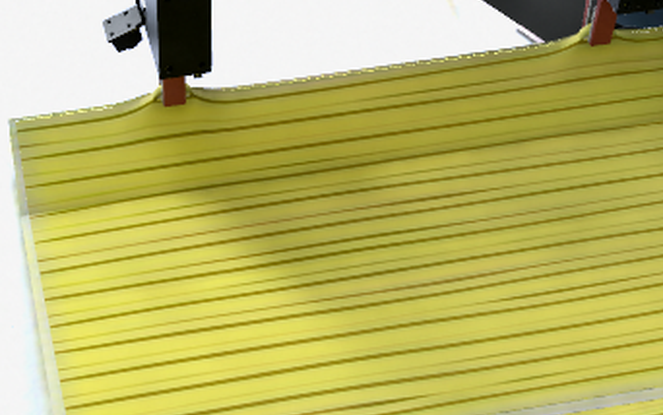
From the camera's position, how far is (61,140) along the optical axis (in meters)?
1.55

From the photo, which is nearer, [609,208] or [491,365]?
[491,365]

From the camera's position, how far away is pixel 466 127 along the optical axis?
5.383 ft

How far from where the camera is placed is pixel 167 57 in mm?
1427

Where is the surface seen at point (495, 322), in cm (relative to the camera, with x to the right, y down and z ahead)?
(14.1, 9.9, 156.0)

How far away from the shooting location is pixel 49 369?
1.50 meters

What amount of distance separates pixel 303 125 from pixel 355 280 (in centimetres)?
14.7

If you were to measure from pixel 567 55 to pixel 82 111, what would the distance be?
1.449 feet

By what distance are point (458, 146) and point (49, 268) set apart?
388 mm

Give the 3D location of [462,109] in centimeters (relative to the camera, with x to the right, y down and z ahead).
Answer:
(11.9, -8.9, 163.4)

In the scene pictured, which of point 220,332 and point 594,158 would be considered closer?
point 220,332

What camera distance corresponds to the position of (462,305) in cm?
156.6

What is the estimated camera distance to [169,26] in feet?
4.61

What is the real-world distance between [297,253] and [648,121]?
0.36 metres

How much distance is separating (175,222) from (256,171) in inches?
3.45

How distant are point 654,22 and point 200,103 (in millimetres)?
1382

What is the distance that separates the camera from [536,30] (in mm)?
2349

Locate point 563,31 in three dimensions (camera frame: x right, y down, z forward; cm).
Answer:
(30.2, -22.9, 235.2)

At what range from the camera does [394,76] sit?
5.272ft

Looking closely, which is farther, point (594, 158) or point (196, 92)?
point (594, 158)

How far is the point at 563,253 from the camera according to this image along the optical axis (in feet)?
5.27
